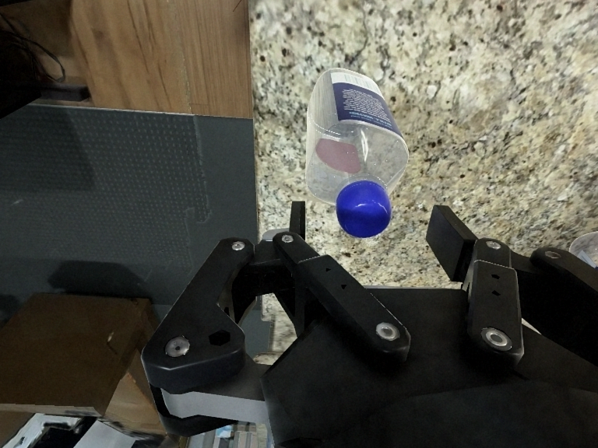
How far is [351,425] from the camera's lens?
0.199 feet

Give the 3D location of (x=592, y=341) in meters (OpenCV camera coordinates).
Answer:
(0.096, 0.038, 0.101)

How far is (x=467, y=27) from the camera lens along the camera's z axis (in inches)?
10.39

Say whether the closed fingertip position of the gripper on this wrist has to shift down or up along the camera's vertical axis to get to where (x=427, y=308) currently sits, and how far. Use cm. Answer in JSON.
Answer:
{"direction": "down", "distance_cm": 2.9}

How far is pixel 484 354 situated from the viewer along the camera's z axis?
0.232 feet

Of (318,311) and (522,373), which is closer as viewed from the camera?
(522,373)

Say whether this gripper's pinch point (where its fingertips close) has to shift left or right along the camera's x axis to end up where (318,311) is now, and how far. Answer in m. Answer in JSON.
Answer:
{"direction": "left", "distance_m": 0.029}

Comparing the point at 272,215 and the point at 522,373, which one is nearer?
the point at 522,373

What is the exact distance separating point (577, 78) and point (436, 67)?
132mm

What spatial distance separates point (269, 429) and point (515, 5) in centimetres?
34.3

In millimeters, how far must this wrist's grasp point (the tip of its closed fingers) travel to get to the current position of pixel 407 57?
193

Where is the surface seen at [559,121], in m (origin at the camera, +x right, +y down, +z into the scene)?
(0.265, -0.104, 0.315)

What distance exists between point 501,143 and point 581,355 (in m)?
0.30

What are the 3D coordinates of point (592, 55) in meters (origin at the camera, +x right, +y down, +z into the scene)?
(0.260, -0.150, 0.275)

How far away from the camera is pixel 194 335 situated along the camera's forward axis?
0.08 metres

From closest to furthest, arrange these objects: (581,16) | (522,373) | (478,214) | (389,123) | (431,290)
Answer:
(522,373)
(431,290)
(389,123)
(581,16)
(478,214)

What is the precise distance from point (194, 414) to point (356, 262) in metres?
0.41

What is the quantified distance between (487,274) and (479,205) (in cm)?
34.1

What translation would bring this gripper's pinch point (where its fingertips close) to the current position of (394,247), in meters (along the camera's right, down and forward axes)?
(0.100, 0.038, 0.272)

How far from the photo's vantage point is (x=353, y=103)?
0.22 meters

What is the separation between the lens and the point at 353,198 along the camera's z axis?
17.0 cm

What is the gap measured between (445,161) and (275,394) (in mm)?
347

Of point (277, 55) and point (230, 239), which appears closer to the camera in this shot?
point (230, 239)

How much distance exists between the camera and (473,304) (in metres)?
0.08

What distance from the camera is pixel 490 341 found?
7.1 cm

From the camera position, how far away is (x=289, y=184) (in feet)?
1.23

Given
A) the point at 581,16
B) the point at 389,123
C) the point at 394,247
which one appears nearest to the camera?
the point at 389,123
